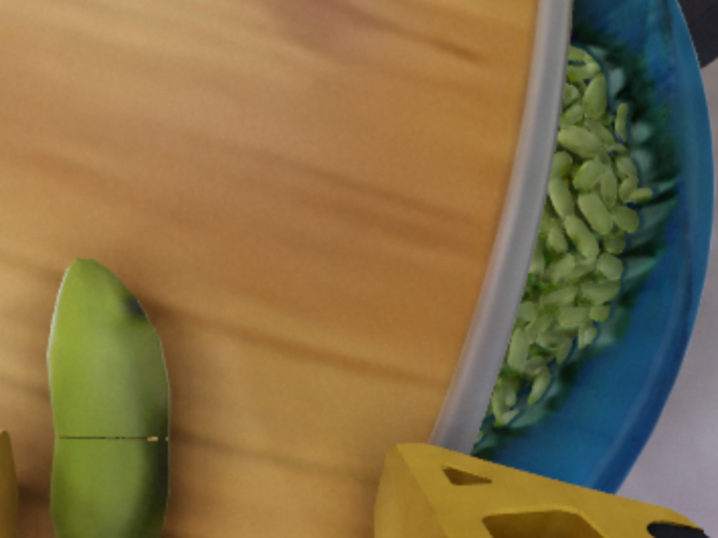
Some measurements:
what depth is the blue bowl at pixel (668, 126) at Around 28.9cm.
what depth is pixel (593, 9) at Around 31.8cm.
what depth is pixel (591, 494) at Around 7.6cm.
